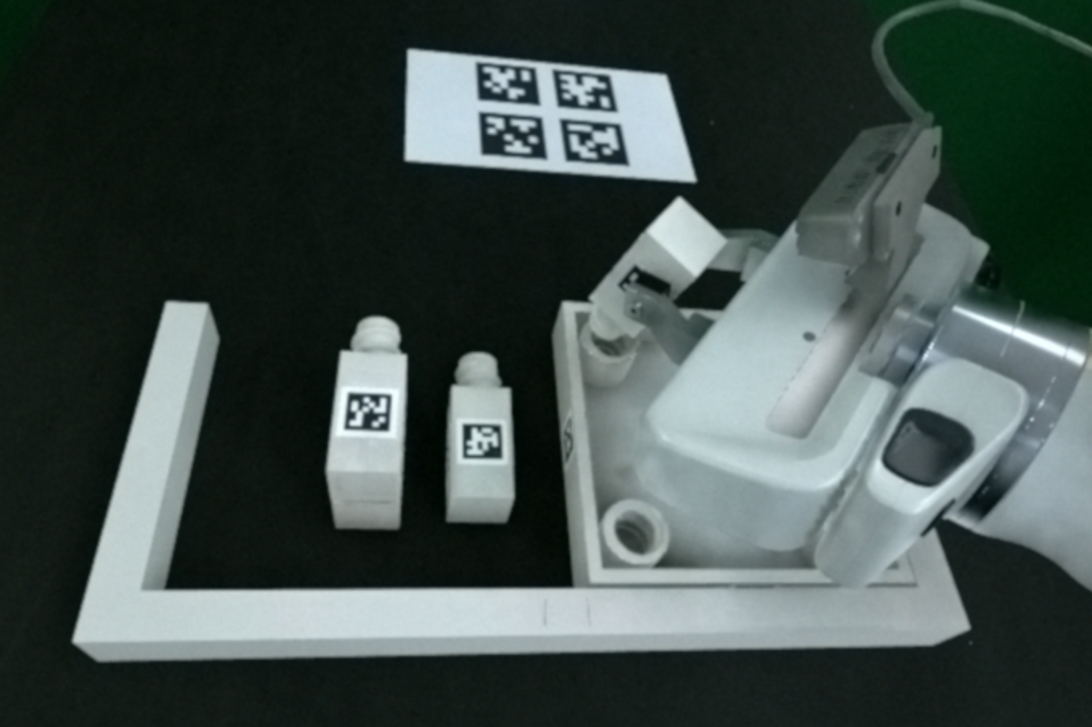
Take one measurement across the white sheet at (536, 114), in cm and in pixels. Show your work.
Actual span ≈ 21.1 cm
Opposite edges: (406, 105), (680, 125)
Span in the image = √((680 - 406)² + (125 - 105)²) = 275 px
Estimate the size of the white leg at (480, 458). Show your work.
Actual span ≈ 8.9 cm
Opposite edges: (480, 353), (480, 521)
Span in the image = 521 - 353 = 168 px
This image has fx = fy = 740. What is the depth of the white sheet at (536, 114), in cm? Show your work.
Depth = focal length · actual span / span in the image = 740 · 21.1 / 275 = 56.8 cm
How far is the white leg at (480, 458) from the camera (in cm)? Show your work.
Depth = focal length · actual span / span in the image = 740 · 8.9 / 168 = 39.2 cm
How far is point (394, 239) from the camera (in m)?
0.467
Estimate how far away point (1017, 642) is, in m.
0.384
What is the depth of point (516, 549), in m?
0.368
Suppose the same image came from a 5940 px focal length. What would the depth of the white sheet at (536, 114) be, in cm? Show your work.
Depth = focal length · actual span / span in the image = 5940 · 21.1 / 275 = 455.8 cm
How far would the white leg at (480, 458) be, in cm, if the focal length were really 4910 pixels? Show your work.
Depth = focal length · actual span / span in the image = 4910 · 8.9 / 168 = 260.1 cm
